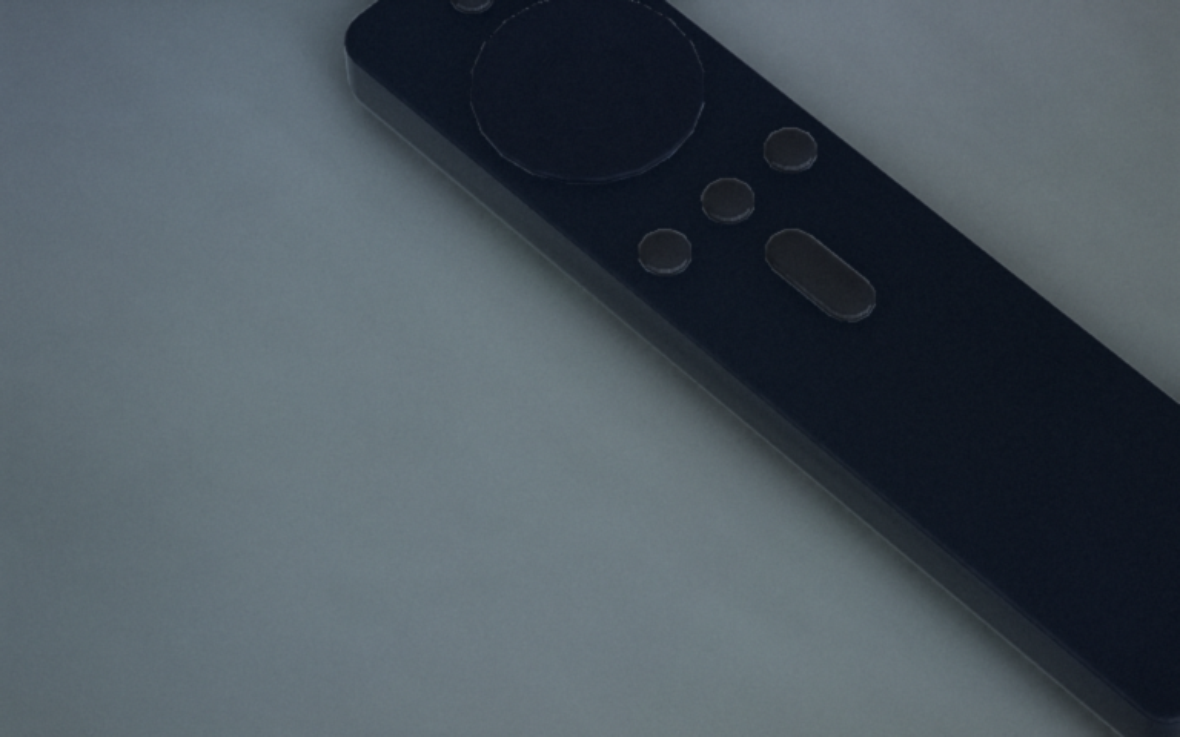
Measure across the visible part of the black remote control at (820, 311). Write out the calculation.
True span ~ 3.8 cm
Edge pixels: (734, 415), (917, 196)
Span in the image = sqrt((917 - 734)**2 + (415 - 196)**2) = 285 px
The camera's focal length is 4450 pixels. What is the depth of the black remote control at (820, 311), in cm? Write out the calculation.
Distance = focal length * true span / span in the image = 4450 * 3.8 / 285 = 59.3 cm
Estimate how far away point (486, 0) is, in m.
0.592
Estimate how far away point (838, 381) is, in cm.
55.9
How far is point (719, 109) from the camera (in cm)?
58.3
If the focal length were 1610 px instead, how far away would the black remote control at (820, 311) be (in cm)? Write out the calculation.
Distance = focal length * true span / span in the image = 1610 * 3.8 / 285 = 21.5 cm
